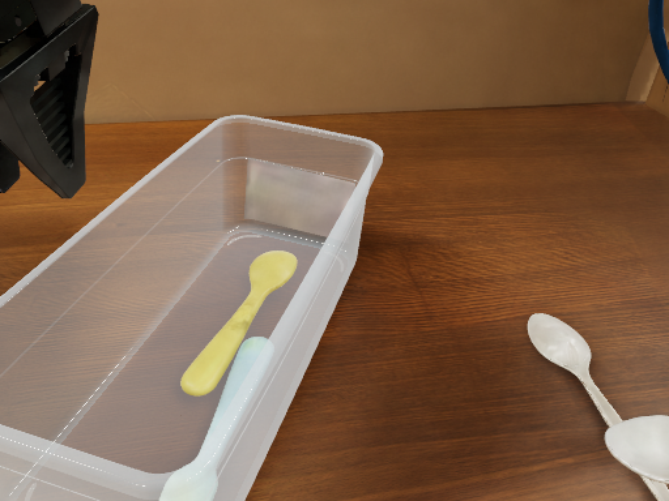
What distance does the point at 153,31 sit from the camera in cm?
64.1

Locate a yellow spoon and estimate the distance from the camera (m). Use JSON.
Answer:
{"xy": [205, 367], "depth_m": 0.381}

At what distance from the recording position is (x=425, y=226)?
55.9 centimetres

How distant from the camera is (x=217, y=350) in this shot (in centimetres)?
39.5

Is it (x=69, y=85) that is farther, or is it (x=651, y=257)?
(x=651, y=257)

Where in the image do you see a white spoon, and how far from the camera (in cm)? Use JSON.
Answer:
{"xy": [541, 325], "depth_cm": 44.4}

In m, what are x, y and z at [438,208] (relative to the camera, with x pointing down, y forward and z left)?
(-0.040, 0.587, -0.099)

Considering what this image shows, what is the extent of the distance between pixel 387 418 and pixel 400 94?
1.612ft

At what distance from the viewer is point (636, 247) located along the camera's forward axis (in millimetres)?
557

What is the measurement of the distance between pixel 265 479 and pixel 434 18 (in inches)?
22.47

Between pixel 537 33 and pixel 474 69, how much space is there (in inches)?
3.49

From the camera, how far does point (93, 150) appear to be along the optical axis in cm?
62.8

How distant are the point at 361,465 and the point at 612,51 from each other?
2.305 feet

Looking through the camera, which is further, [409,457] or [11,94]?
[409,457]

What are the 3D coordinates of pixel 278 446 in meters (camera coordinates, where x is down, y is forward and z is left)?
(0.112, 0.352, 0.032)

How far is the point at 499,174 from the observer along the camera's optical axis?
2.152ft

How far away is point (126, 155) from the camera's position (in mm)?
625

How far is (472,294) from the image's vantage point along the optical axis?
48.2 centimetres

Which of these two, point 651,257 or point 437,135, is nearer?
point 651,257
